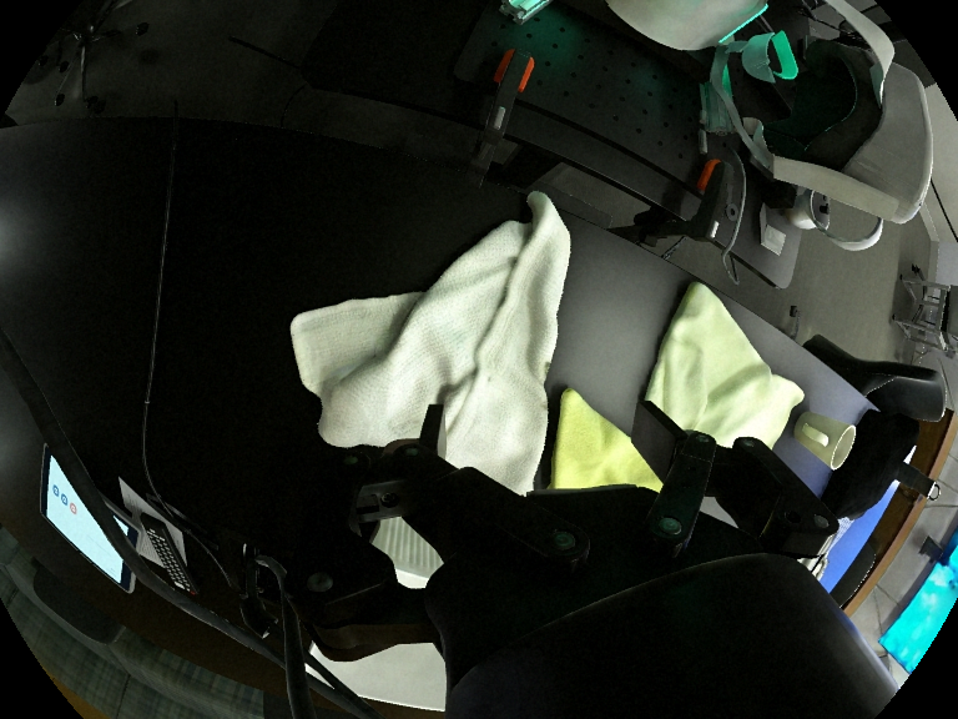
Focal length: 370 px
- Would you say pixel x=546, y=402 is left or right of the gripper? Reply in plain English.
- Right, no doubt.
- Say whether pixel x=162, y=282 is less than 27 centimetres from the pincer tips. True or false?
- false
- Fingertips: closer than 50 centimetres to pixel x=530, y=412? True or false?
- true
- Could you estimate how far pixel x=546, y=402 is from the camera? Reply in plain English.
- Pixel x=546, y=402 sits about 40.4 centimetres away.
